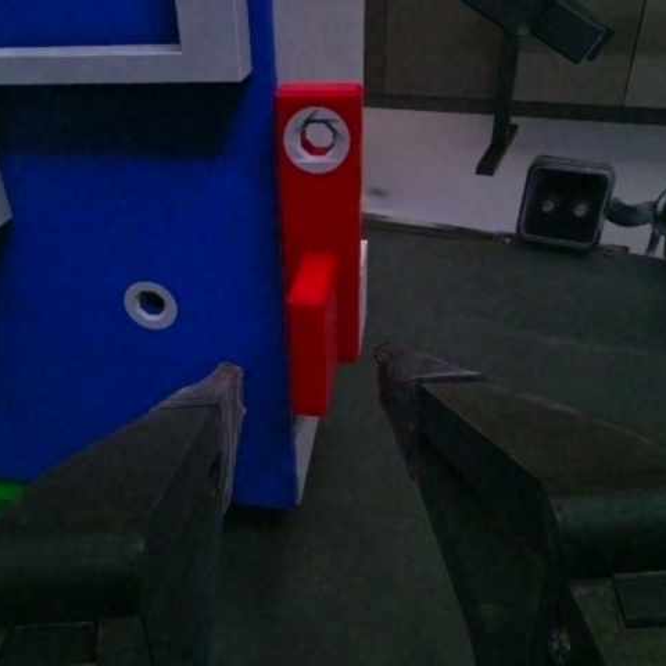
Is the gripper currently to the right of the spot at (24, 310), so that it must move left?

Yep

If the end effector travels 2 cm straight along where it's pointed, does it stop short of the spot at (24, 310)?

Yep

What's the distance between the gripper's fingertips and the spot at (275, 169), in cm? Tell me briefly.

Distance from the claw tips to the spot at (275, 169) is estimated at 4.6 cm.

